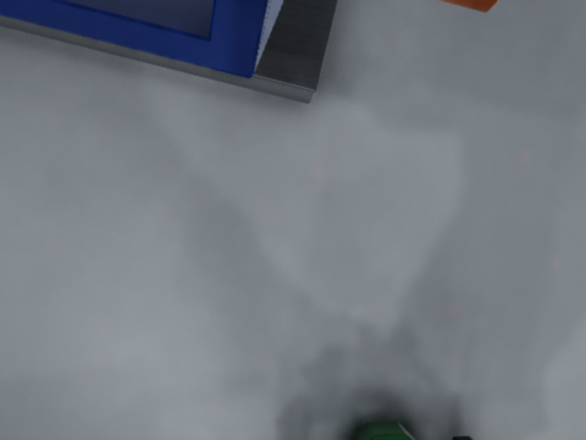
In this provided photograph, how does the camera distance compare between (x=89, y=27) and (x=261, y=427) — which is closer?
(x=89, y=27)

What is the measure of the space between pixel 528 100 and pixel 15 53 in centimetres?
18.7

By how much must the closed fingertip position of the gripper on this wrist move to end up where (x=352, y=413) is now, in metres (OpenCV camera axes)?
(-0.011, -0.015, 0.008)

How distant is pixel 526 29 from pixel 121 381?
196 millimetres

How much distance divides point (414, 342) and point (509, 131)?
0.086 metres

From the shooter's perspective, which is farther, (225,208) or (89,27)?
(225,208)

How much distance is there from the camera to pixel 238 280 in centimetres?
18.5

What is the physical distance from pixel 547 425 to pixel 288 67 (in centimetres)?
16.1

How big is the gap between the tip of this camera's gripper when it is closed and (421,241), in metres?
0.080

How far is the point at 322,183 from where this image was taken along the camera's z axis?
18.7 centimetres

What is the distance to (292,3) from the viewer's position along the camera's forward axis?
167 millimetres

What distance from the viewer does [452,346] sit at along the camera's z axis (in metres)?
0.191

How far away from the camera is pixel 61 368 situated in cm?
17.9

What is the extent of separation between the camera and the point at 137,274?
0.596 feet

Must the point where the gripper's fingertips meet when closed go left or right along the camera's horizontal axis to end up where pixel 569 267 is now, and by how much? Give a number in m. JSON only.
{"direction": "right", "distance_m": 0.070}

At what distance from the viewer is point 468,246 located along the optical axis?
0.628ft

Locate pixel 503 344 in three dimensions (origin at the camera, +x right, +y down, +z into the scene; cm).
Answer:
(7.8, 4.6, 19.2)

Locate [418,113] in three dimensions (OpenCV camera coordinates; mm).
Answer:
(46, -39, 190)

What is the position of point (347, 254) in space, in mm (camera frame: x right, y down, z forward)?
(20, 13, 188)

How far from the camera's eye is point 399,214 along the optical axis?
7.45 inches

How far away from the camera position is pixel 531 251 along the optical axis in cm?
19.3

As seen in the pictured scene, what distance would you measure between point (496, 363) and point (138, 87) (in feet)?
0.541

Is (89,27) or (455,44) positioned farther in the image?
(455,44)

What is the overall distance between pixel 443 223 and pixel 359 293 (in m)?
0.041
